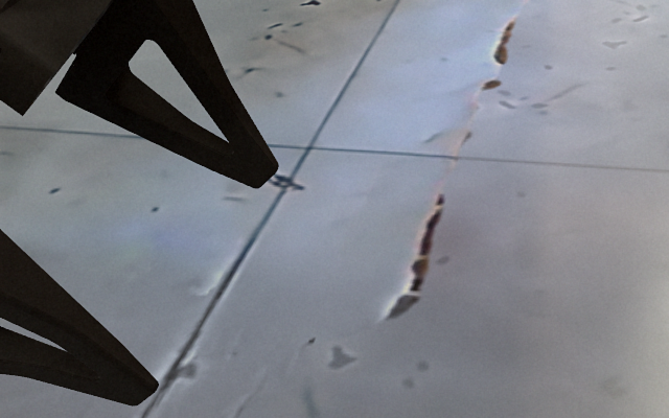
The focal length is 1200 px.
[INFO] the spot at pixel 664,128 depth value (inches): 49.6
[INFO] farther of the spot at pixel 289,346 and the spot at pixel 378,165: spot at pixel 378,165
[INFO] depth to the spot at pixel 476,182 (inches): 47.2
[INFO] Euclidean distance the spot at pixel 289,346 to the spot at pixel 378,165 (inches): 12.0
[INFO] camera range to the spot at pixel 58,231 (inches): 46.6
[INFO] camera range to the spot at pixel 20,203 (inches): 48.7
